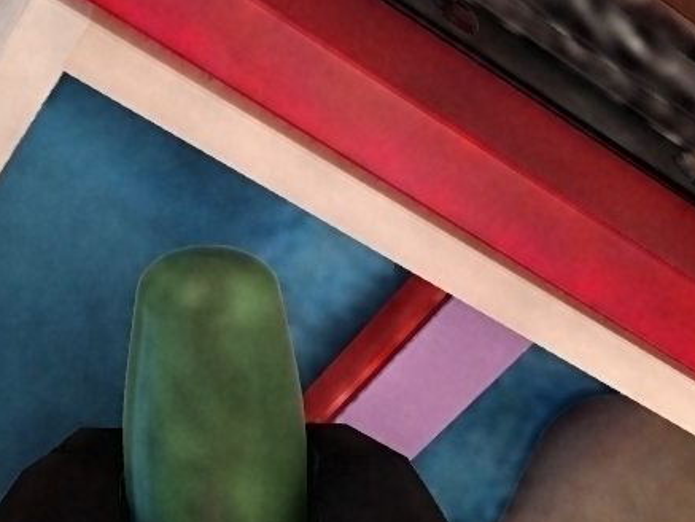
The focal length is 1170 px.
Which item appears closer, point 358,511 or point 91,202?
point 358,511

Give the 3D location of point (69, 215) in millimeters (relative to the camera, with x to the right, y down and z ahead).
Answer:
(-40, -6, 165)

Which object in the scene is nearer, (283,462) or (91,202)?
(283,462)

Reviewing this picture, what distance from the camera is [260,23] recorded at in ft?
0.329

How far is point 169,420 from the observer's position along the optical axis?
0.373ft

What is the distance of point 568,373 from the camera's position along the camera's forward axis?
0.180m

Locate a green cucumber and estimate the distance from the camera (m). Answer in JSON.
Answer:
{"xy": [199, 370], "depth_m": 0.112}

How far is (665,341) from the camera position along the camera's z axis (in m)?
0.122

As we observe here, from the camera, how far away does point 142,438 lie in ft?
0.381

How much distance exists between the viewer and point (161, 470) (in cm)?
11.6

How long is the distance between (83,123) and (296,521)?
0.061 metres

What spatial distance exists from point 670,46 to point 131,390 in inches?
3.06

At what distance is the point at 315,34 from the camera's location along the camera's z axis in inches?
3.99

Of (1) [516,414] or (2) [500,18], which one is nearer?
(2) [500,18]

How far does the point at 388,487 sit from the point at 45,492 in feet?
0.119

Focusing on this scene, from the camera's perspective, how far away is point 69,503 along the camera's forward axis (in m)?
0.121

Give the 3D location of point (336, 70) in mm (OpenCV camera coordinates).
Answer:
(-1, -17, 103)

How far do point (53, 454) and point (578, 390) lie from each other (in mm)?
88
